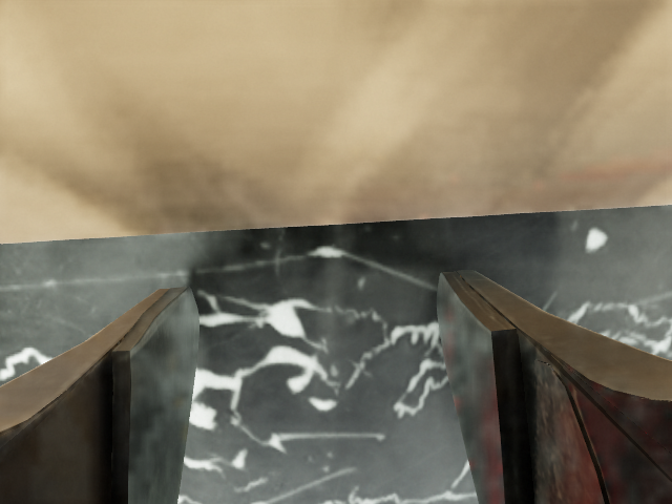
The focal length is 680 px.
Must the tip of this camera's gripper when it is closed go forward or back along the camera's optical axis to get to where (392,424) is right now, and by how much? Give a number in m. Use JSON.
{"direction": "forward", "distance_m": 0.028}

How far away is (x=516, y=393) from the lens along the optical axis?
0.354ft

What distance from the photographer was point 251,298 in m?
0.162

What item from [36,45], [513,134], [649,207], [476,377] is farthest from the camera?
[649,207]

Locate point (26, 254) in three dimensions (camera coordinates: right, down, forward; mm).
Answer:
(-72, 1, 159)

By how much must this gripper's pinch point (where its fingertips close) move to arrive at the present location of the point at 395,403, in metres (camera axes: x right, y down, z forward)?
(0.018, 0.035, 0.026)

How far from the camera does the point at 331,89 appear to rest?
0.074 metres

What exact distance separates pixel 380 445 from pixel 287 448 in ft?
0.079

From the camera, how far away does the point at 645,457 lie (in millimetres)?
69

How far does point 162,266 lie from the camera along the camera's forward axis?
0.524ft

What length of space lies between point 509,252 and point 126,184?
0.093 metres

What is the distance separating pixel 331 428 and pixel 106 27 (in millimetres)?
130

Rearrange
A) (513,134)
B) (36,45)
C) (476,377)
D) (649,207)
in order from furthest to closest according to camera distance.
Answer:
(649,207), (476,377), (513,134), (36,45)

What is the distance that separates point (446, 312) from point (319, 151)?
0.209ft

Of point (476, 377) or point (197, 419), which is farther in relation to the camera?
point (197, 419)

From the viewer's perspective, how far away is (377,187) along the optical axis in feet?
0.339

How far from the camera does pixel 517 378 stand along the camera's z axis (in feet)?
0.354

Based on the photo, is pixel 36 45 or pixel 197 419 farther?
pixel 197 419

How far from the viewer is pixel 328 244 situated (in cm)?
15.8

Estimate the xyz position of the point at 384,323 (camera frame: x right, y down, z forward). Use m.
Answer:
(0.012, 0.017, 0.164)

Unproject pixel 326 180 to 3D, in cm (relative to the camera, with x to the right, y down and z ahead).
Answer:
(-0.1, -1.1, 10.0)

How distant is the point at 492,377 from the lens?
109 mm

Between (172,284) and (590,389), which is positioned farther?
(172,284)

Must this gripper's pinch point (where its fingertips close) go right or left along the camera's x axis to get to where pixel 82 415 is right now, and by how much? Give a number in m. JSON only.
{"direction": "left", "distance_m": 0.033}

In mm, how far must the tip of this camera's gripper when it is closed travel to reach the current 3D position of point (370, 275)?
19

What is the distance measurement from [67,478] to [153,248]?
0.074m
